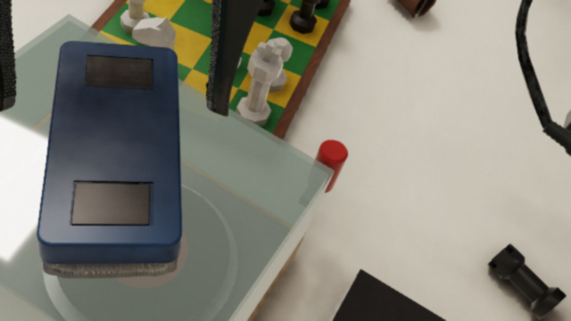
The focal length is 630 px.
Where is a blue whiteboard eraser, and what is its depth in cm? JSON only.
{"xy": [132, 117], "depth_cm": 27.6}
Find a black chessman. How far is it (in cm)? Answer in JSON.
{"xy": [302, 22], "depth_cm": 49.1}
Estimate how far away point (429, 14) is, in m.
0.564
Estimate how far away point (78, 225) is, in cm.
24.1
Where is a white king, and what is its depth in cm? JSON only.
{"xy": [251, 105], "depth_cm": 42.0}
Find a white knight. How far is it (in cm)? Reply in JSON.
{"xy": [147, 28], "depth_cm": 40.1}
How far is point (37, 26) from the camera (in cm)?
45.7
